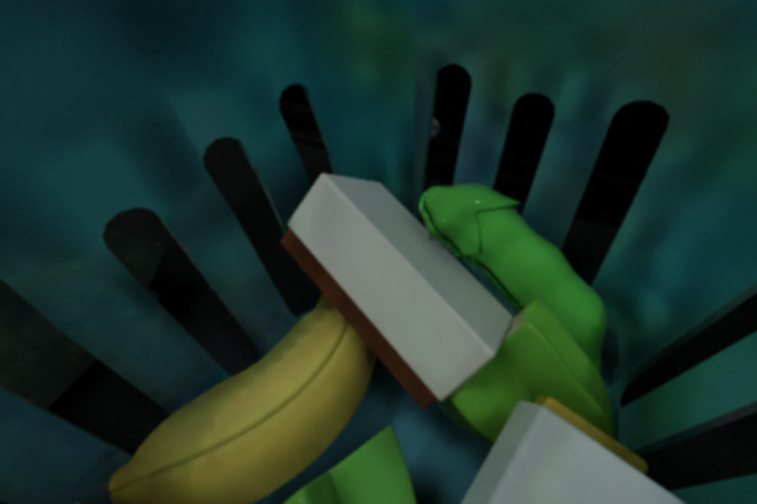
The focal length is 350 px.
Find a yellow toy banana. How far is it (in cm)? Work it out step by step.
Pixel: (203, 437)
Edge pixels: (211, 388), (286, 481)
Size in the image = sqrt((286 - 211)^2 + (481 - 388)^2) = 119 px
True size ≈ 3.4 cm
Distance = focal length * true size / size in the image = 350 * 3.4 / 119 = 10.0 cm
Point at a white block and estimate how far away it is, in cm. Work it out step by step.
Pixel: (409, 262)
Edge pixels: (319, 177), (482, 366)
Size in the image = sqrt((482 - 319)^2 + (366 - 177)^2) = 250 px
True size ≈ 6.9 cm
Distance = focal length * true size / size in the image = 350 * 6.9 / 250 = 9.7 cm
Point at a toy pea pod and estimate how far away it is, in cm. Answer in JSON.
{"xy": [486, 278], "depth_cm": 13.1}
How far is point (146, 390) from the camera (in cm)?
10.4
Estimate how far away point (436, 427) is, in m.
0.122
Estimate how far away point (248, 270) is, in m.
0.124
